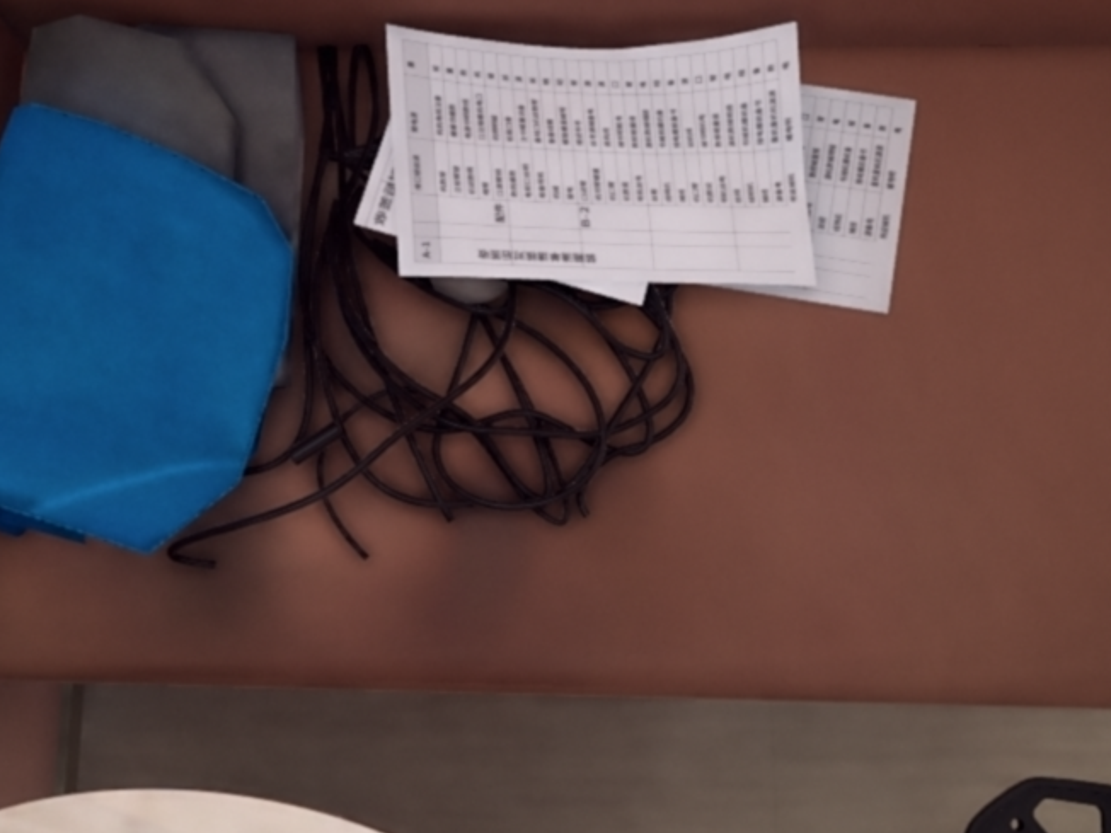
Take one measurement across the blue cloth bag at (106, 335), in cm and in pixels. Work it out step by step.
Real size: about 29.6 cm
Edge pixels: (37, 531), (173, 151)
Size in pixels = sqrt((173 - 37)^2 + (531 - 151)^2) = 404 px
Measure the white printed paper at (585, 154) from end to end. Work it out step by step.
Real size: about 30.6 cm
Edge pixels: (393, 155), (802, 154)
Size in pixels = sqrt((802 - 393)^2 + (155 - 154)^2) = 409 px
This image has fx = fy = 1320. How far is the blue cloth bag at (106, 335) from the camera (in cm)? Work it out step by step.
Depth = focal length * real size / size in pixels = 1320 * 29.6 / 404 = 96.7 cm
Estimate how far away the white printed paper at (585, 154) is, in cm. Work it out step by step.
Depth = focal length * real size / size in pixels = 1320 * 30.6 / 409 = 98.8 cm
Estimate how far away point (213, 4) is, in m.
0.997
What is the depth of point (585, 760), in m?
1.399
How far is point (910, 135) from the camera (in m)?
1.017
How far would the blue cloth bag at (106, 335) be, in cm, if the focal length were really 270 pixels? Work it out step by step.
Depth = focal length * real size / size in pixels = 270 * 29.6 / 404 = 19.8 cm
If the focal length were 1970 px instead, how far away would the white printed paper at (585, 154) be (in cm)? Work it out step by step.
Depth = focal length * real size / size in pixels = 1970 * 30.6 / 409 = 147.4 cm
